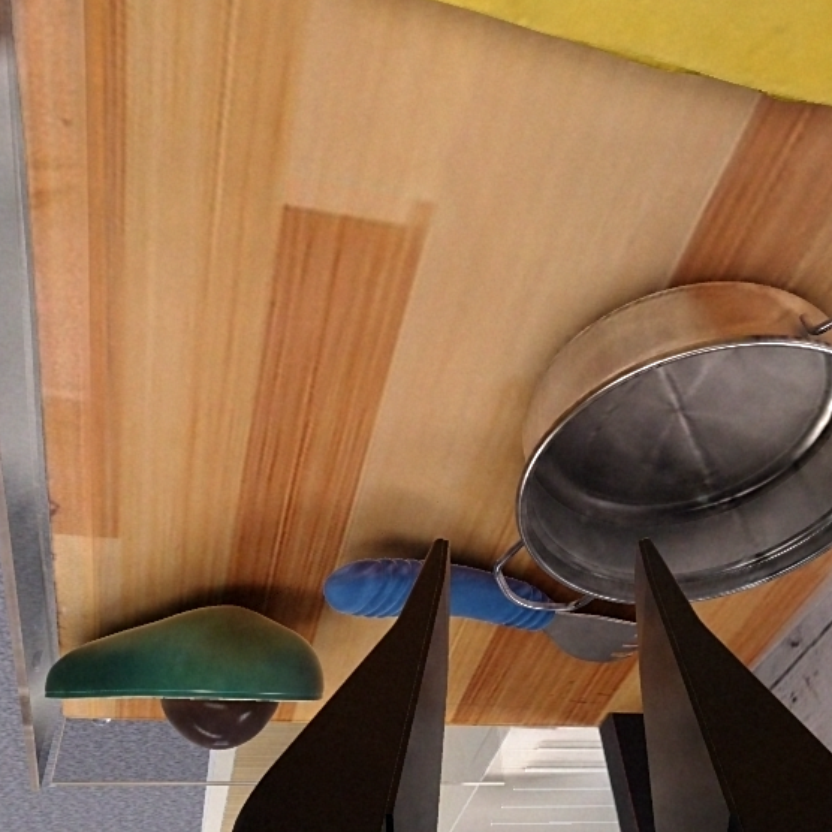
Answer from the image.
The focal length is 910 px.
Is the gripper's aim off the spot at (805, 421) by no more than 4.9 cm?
Nope
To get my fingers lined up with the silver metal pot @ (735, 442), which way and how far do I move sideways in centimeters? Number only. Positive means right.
5.8
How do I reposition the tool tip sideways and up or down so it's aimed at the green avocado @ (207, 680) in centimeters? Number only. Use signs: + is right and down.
(-8.8, 5.9)
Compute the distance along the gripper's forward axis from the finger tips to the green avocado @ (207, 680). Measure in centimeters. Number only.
3.4
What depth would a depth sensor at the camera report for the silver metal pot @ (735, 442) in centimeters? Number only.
25.9
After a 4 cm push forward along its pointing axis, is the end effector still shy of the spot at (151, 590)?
Yep
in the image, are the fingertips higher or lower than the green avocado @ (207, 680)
Higher
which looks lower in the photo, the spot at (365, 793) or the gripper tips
The spot at (365, 793)
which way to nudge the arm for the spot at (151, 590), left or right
left
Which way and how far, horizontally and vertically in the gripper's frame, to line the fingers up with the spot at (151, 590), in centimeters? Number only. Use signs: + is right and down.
(-11.5, 5.6)
